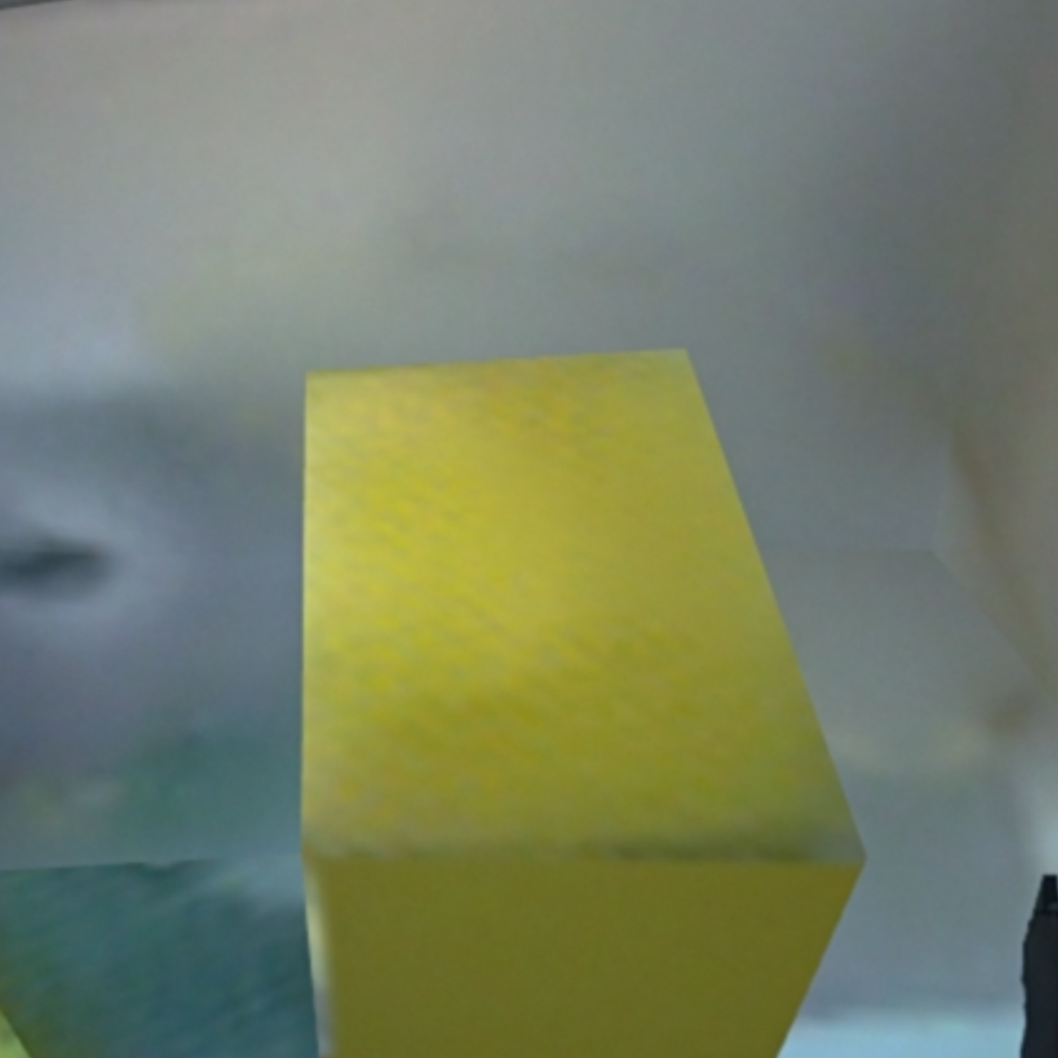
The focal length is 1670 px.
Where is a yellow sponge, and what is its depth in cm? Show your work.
Position in the image: (620, 898)
Opposite edges: (303, 708), (814, 708)
Size in pixels = 814 - 303 = 511 px
Actual size ≈ 5.8 cm
Distance = focal length · actual size / size in pixels = 1670 · 5.8 / 511 = 19.0 cm
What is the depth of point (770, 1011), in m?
0.19
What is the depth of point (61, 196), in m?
0.24
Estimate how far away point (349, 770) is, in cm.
18.5
